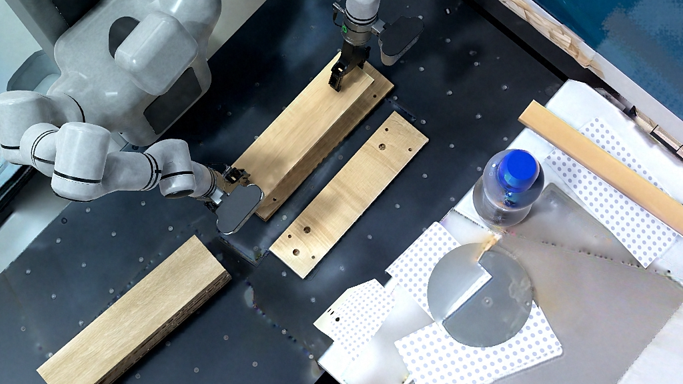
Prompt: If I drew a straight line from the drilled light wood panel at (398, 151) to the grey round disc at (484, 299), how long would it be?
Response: 0.36 metres

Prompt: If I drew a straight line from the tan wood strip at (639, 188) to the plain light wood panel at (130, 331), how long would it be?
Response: 0.98 metres

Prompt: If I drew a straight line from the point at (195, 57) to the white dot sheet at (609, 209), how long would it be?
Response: 0.82 metres

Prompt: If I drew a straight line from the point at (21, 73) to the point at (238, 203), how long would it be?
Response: 1.48 metres

